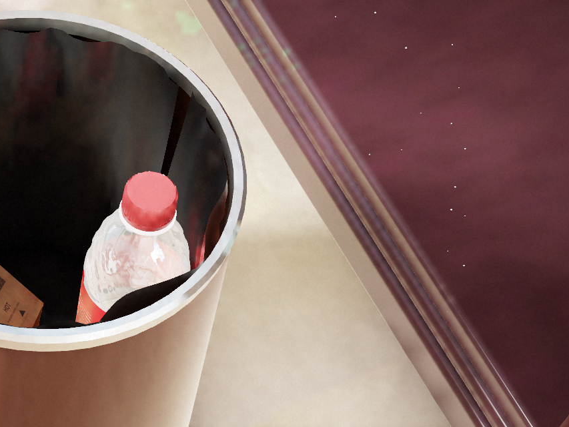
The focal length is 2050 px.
Is the spot at x=199, y=219 less than 3ft out from the lens? True or false?
False
The spot at x=483, y=158 — depth? Use feet. Tell me briefly.
Somewhere near 4.4ft.
I want to know how far the spot at x=218, y=322 is from the camera. Use feet. Tell me briefly.
Somewhere near 4.4ft.
If I'm looking through this camera, how far away is the spot at x=336, y=319? Use feet. Answer in a sentence.
It's 4.5ft away.
Length of the straight line joining the spot at x=320, y=354 and the spot at x=199, y=219? Use feet. Tell me briefly.
Roughly 0.6ft.
Estimate how far from the lens the spot at x=406, y=316 is. Use feet. Tell me briefly.
Looks like 4.3ft.
Depth to the spot at x=334, y=137, please. Use feet. Answer in a sentence.
The camera is 4.4ft from the spot at x=334, y=137.
